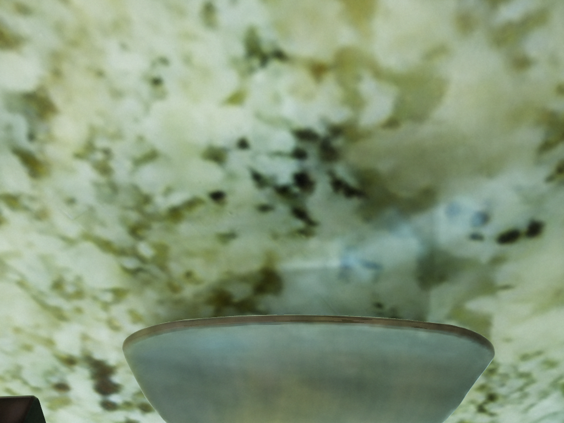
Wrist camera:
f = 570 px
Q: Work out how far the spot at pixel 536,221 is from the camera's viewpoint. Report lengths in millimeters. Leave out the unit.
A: 122
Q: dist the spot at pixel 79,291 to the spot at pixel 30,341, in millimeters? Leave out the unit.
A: 23
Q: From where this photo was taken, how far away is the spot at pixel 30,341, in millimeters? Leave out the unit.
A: 143
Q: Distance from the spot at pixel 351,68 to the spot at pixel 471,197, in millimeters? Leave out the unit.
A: 38
